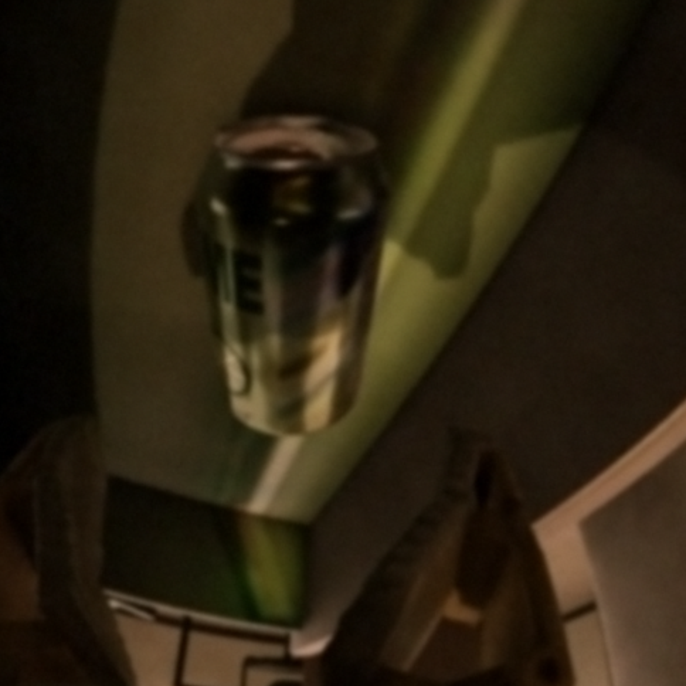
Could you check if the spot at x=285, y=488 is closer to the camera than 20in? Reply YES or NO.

YES

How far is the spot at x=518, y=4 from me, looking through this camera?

Its depth is about 4.9in.

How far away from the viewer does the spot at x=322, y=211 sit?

The depth is 4.7in.

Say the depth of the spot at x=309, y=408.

Its depth is about 6.8in.

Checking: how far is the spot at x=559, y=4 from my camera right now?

It's 4.8in away.

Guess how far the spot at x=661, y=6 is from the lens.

About 4.2in from the camera.

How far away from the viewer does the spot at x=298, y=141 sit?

5.3in or so.

